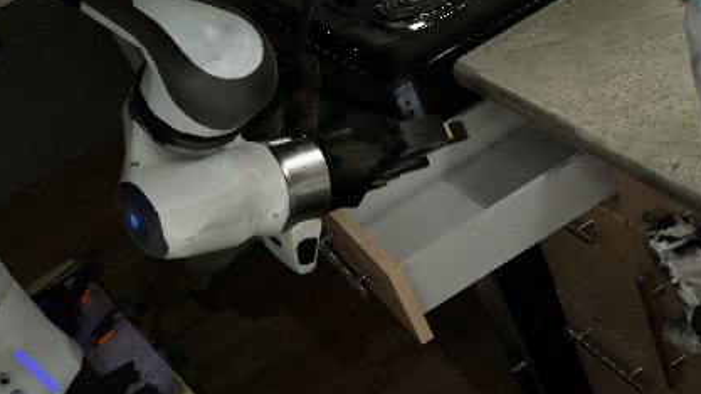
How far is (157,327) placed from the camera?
1317 millimetres

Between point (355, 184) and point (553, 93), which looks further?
point (553, 93)

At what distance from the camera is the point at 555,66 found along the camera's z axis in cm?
125.4

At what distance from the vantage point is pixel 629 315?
4.487ft

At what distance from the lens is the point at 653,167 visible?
0.999 m

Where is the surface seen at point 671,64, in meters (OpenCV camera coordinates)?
(0.388, -0.159, 1.143)

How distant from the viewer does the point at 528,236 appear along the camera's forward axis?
1.183 meters

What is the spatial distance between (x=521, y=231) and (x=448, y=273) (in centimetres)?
11.0

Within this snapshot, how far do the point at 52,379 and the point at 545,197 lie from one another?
25.79 inches

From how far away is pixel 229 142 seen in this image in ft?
2.663

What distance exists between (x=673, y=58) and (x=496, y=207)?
0.921ft

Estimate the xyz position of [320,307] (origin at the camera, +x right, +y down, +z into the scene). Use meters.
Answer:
(-0.083, 0.300, 2.521)

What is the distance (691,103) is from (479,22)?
40.7 cm

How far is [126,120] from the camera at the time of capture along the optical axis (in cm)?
82.6

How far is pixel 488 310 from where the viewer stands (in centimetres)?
159.0

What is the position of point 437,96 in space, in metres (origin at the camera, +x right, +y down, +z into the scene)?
(0.130, -0.149, 1.406)

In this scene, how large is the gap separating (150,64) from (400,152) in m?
0.252

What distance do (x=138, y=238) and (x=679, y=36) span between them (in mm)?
752

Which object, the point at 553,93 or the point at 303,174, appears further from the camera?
the point at 553,93

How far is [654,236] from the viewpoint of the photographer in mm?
1023
